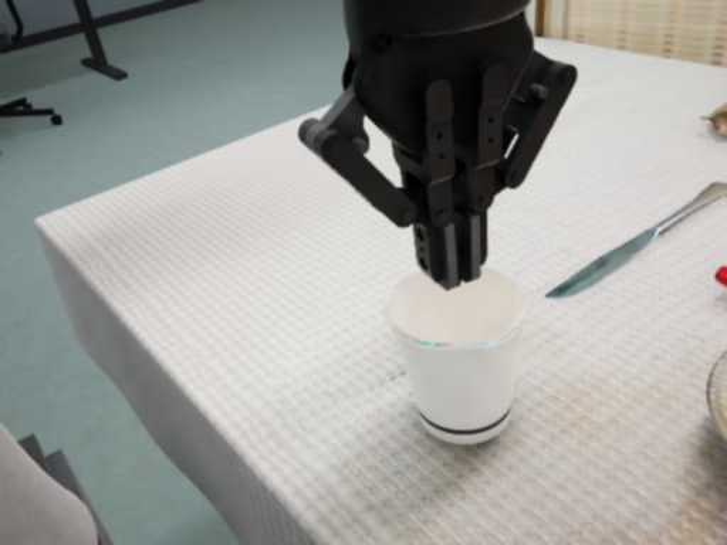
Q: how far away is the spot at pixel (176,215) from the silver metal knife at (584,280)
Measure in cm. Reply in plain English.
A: Straight line: 38.8 cm.
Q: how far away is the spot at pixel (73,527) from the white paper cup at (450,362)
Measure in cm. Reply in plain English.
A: Straight line: 20.4 cm.
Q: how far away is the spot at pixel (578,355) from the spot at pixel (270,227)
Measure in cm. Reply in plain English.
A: Straight line: 30.4 cm.
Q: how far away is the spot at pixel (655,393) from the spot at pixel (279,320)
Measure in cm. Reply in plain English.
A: Straight line: 25.4 cm.
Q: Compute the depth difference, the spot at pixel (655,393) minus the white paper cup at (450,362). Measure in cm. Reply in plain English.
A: By about 5.6 cm.
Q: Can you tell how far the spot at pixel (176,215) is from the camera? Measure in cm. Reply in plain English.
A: About 65.1 cm.
